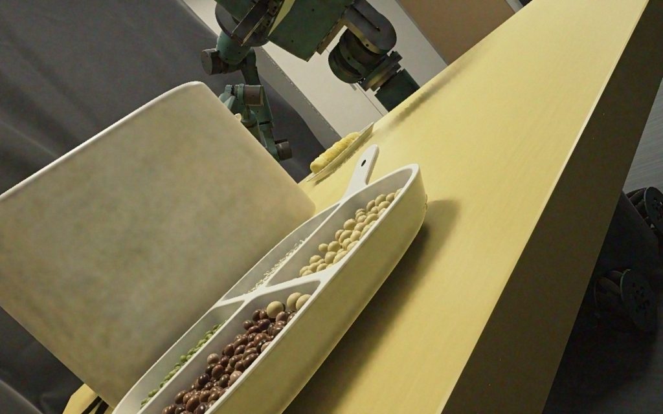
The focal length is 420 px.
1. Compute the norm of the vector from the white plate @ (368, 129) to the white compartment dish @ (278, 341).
Between the white plate @ (368, 129) and the white compartment dish @ (278, 341), the distance is 644 millimeters.
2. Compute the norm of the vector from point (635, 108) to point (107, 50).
Between point (635, 108) and point (107, 50), the distance is 1962 millimeters.
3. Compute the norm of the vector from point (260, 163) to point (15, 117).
Between point (260, 163) and point (15, 117), the distance is 1633 millimeters.
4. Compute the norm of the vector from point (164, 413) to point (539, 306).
Between point (164, 413) and point (539, 306), the distance is 138 millimeters.
